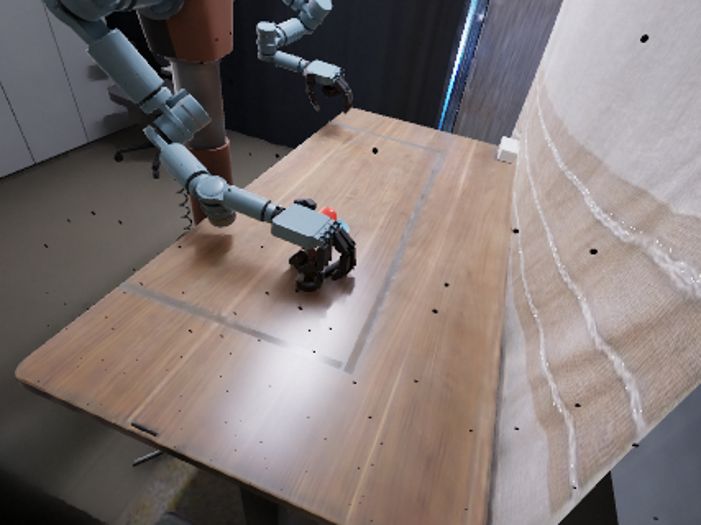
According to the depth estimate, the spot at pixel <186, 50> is 3.6 ft from the camera.
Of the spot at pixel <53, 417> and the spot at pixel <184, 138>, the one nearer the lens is the spot at pixel <184, 138>.
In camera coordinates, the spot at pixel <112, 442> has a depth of 4.6 ft.
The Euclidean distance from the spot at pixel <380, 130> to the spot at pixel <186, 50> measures 2.4 ft.
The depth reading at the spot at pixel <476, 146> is 5.1 ft.
